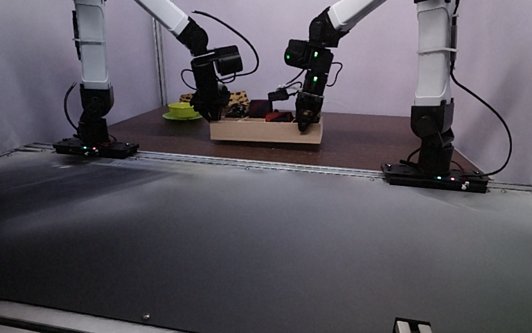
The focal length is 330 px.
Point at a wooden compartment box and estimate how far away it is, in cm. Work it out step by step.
Position in the image: (285, 134)
Endpoints: (209, 128), (322, 130)
Apparent size = sqrt((322 - 209)^2 + (130 - 128)^2) = 113 px
Actual size ≈ 31.4 cm
Depth = focal length * actual size / apparent size = 330 * 31.4 / 113 = 91.7 cm
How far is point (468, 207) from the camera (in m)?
0.592
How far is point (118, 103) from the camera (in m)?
1.276
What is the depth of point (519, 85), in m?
0.790
